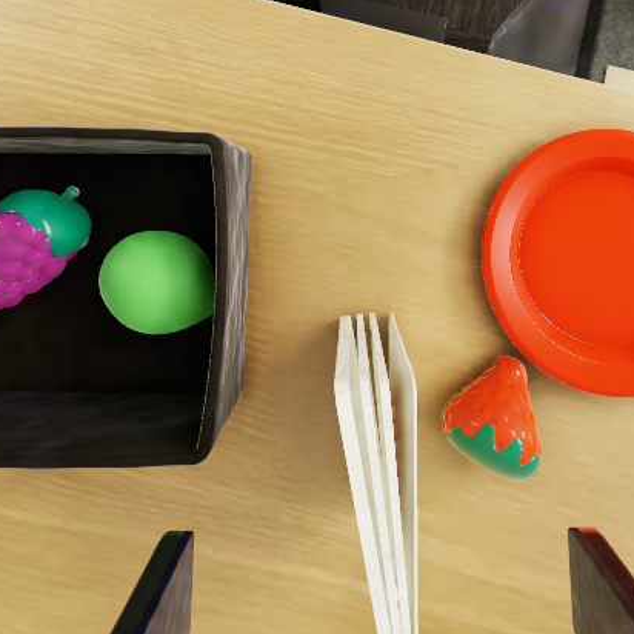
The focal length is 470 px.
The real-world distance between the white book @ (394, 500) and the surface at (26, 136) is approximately 20 centimeters.
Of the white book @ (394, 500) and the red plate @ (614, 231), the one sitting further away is the red plate.
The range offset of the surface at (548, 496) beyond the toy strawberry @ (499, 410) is 5 centimeters.
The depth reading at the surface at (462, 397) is 25 centimeters.
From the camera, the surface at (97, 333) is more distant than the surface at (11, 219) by 6 centimeters.
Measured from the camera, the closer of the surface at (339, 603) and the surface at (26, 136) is the surface at (26, 136).
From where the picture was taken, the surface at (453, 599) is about 31 centimeters away.
